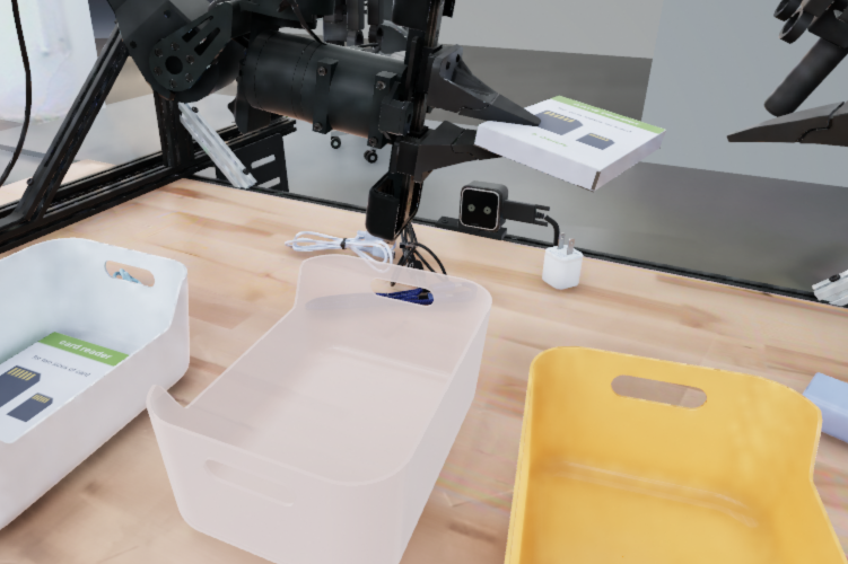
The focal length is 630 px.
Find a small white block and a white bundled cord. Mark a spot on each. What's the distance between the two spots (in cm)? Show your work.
Small white block: pixel (562, 263), depth ≈ 56.6 cm
White bundled cord: pixel (353, 246), depth ≈ 63.4 cm
Difference across the image ≈ 19.1 cm
Depth difference = 63.4 - 56.6 = 6.8 cm
Total distance = sqrt(difference across the image^2 + depth difference^2) = sqrt(19.1^2 + 6.8^2) = 20.3 cm
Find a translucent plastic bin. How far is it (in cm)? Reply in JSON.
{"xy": [365, 455], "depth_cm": 38.4}
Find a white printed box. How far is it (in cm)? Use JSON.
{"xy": [610, 139], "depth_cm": 39.2}
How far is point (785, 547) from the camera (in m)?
0.309
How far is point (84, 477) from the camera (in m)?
0.369
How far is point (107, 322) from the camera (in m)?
0.492
